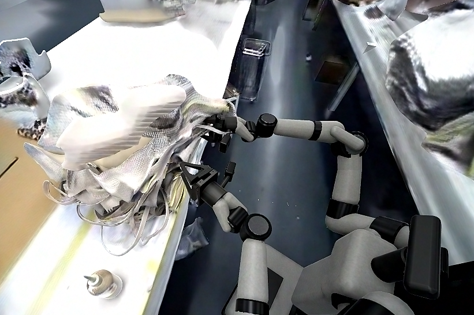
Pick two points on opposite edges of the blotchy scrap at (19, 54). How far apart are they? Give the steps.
Actual span ≈ 20.4 cm
Edge pixels: (18, 77), (20, 38)
Span in pixels = √((20 − 18)² + (77 − 38)²) = 39 px
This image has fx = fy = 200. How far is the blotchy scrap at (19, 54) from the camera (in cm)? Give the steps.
Distance = focal length × actual span ÷ span in pixels = 200 × 20.4 ÷ 39 = 104.6 cm
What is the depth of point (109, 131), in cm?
40.0
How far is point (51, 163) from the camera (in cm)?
53.1
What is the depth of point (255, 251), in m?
0.427
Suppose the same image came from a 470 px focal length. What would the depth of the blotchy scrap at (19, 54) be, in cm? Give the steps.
Distance = focal length × actual span ÷ span in pixels = 470 × 20.4 ÷ 39 = 245.8 cm
